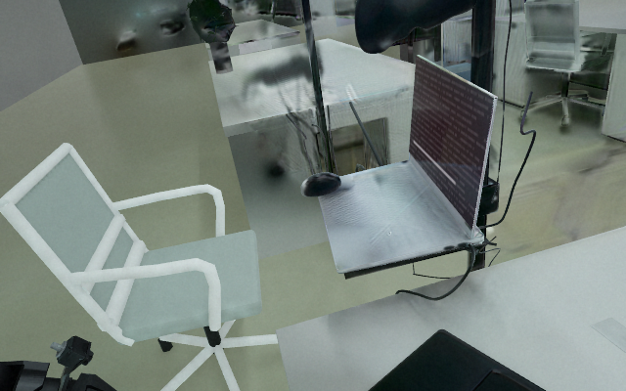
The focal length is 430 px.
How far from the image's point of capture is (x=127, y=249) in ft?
5.106

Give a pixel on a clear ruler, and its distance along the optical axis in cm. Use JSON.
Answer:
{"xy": [608, 331], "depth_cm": 68.8}

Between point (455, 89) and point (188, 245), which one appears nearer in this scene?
point (455, 89)

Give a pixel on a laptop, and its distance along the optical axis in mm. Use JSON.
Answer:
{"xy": [432, 211], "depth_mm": 829}

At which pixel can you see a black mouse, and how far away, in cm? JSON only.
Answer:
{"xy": [331, 183], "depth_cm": 97.8}

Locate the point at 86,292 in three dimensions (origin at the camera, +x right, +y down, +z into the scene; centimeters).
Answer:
(-63.9, 27.5, 120.5)

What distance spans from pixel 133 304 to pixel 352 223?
894 mm

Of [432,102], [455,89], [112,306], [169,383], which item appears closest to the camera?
[455,89]

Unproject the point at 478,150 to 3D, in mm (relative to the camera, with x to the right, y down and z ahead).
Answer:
(264, -72, 678)

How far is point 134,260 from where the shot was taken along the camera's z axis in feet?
5.000

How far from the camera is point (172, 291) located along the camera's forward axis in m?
1.409

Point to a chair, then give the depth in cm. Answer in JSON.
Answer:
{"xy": [55, 221], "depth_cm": 122.3}

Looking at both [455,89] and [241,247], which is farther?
[241,247]

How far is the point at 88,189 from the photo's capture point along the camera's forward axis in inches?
57.87

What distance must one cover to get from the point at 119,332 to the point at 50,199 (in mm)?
440

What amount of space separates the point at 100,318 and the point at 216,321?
33.0 cm

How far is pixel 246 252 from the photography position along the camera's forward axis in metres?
1.553

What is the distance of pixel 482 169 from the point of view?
0.674 metres

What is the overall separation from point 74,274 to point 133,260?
1.164 feet

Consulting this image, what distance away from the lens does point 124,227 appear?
159.7 cm

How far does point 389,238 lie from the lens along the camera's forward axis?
784 mm
